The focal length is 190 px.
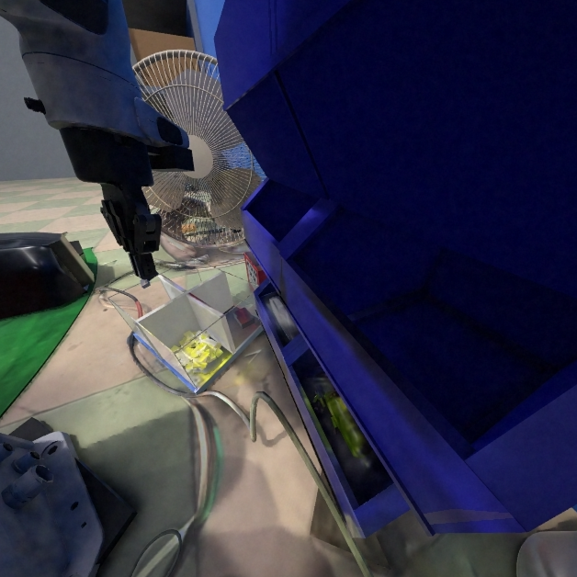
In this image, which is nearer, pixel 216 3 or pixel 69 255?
pixel 69 255

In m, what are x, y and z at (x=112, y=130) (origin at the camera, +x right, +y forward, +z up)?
(-0.184, 0.199, 0.165)

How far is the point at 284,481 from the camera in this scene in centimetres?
20.4

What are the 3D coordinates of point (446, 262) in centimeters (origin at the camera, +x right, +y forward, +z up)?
(17.9, 21.3, 3.0)

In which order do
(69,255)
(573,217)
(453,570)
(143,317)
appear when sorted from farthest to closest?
(69,255), (143,317), (453,570), (573,217)

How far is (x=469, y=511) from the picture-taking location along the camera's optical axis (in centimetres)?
4.7

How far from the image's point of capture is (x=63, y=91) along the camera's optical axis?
17.3 cm

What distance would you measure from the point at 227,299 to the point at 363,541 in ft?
1.181

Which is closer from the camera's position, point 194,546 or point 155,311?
point 194,546

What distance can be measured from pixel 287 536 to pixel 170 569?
0.102 meters

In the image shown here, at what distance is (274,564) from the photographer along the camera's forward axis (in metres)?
0.163

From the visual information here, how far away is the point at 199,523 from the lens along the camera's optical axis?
0.596 ft

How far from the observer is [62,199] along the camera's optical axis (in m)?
1.334

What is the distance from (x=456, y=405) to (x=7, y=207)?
222.8cm

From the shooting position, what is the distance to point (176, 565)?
163 millimetres

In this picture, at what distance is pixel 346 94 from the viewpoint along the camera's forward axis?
6.2cm

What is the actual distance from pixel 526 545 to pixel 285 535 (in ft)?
0.690

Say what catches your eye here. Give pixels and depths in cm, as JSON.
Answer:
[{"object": "floor fan", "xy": [188, 97], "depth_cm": 43.9}, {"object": "electric cable", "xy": [366, 567], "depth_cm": 13.3}, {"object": "clear plastic parts bin", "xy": [221, 338], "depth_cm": 27.9}, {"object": "large dark plastic panel", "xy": [45, 278], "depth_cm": 40.5}]
